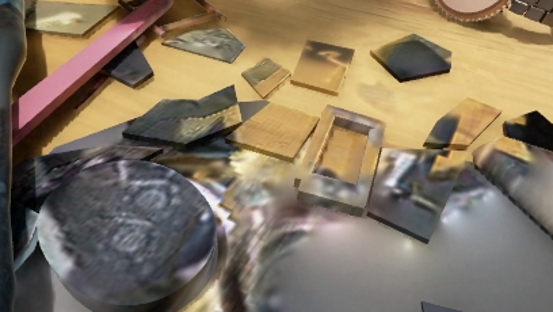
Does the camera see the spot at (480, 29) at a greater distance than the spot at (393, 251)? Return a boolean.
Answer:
true
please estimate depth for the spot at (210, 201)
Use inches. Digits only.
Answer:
4.4
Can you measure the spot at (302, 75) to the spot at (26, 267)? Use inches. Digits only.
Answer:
4.1
